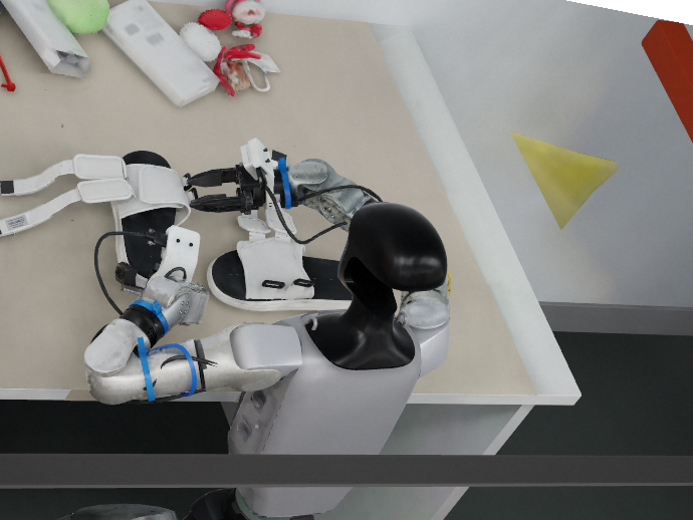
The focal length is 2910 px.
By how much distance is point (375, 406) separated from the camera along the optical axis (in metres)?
3.854

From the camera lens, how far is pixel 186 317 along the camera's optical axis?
386.3 cm

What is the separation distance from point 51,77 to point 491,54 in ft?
3.095

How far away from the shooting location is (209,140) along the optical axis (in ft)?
14.468

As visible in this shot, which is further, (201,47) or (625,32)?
(625,32)

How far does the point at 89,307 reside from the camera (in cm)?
405.4

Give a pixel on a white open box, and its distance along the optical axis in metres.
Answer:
(56, 52), 4.290 metres

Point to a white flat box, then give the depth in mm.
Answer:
[156,59], 4439 mm

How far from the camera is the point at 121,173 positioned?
13.489ft

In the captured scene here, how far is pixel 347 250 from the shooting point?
3755 millimetres

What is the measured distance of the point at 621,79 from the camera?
5163 millimetres

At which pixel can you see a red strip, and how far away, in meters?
(12, 87), 4.268 meters

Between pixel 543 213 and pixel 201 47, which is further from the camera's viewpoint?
pixel 543 213

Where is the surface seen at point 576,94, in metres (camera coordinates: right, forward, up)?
(0.409, 5.154, 0.293)

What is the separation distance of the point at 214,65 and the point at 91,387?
915mm

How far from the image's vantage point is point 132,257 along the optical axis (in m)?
4.039

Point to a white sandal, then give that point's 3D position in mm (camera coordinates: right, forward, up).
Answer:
[140,184], at (-292, 4117, 107)

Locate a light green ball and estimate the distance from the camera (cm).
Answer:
(82, 3), 440.5 cm

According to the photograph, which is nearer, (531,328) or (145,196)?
(145,196)

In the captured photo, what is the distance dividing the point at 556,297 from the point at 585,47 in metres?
0.760

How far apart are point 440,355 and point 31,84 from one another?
805mm

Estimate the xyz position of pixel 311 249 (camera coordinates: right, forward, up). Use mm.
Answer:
(-52, 4352, 16)
